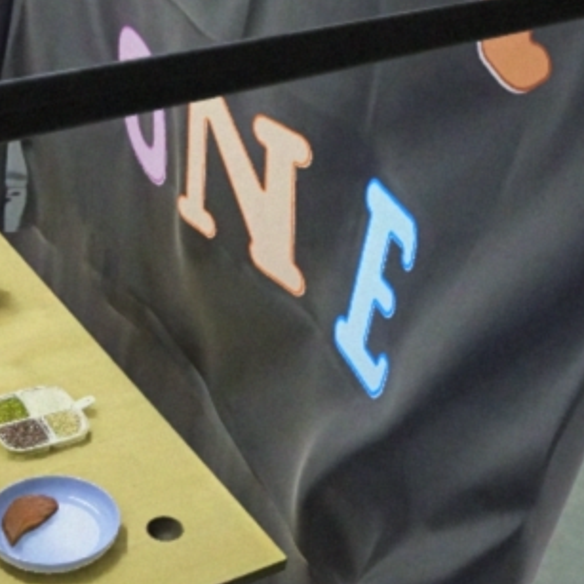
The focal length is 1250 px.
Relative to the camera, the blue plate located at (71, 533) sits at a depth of 6.7 feet.
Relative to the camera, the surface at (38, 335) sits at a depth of 8.3 feet.
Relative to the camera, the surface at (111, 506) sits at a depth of 6.8 feet.
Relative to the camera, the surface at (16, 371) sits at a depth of 7.9 feet.
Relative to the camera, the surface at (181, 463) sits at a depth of 7.3 feet.
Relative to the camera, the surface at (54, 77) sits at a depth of 1.5 feet.
